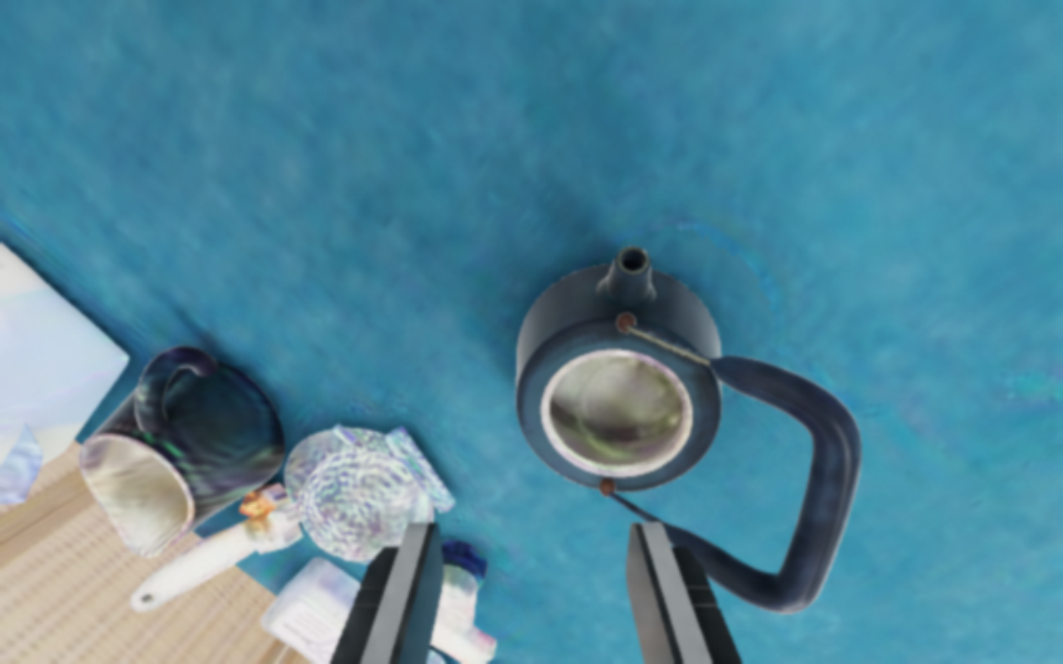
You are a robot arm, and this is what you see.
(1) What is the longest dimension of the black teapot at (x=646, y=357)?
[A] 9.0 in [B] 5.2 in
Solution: [B] 5.2 in
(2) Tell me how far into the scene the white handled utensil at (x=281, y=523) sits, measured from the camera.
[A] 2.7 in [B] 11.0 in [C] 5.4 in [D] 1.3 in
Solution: [B] 11.0 in
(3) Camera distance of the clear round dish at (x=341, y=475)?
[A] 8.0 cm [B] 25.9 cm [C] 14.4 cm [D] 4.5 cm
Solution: [B] 25.9 cm
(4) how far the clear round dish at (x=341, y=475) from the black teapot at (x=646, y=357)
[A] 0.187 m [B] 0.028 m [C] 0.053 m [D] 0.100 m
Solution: [A] 0.187 m
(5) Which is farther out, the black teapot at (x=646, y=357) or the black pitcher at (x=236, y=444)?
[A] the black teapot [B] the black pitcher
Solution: [B] the black pitcher
